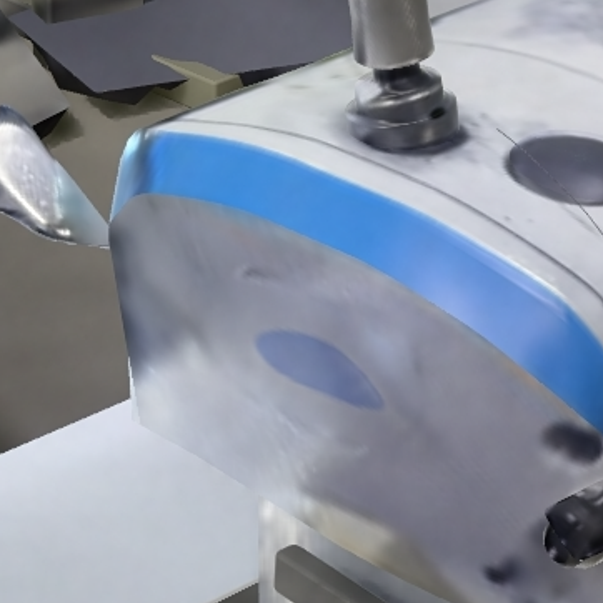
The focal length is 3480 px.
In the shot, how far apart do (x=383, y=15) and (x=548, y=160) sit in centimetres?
3.7

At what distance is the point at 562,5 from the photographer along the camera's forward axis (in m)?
0.65

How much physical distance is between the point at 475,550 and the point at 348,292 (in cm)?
4.8

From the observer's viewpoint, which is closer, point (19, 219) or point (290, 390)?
point (290, 390)

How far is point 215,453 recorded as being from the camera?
62.6cm

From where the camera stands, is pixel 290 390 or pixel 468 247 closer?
pixel 468 247

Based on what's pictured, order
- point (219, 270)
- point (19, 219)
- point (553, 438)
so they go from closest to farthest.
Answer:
point (553, 438)
point (219, 270)
point (19, 219)

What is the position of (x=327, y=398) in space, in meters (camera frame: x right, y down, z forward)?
(0.004, 0.017, 0.593)

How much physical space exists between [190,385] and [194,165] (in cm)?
4.6

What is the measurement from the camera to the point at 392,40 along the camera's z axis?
58.0cm

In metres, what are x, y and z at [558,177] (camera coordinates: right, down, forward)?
(0.043, -0.021, 0.577)

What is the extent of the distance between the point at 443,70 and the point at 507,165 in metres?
0.04

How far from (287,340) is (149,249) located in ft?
0.12

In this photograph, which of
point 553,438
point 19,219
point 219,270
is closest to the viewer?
point 553,438

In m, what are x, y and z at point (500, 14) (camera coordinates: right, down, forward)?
(0.037, -0.054, 0.653)

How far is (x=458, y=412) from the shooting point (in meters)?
0.57

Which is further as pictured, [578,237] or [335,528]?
[335,528]

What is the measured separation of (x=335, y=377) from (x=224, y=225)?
3.2 centimetres

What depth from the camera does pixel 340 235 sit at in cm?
57.1

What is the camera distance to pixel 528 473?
0.56m

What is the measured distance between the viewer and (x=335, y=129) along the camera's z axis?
594 mm

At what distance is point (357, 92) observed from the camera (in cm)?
58.9

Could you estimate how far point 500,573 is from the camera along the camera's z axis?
578mm
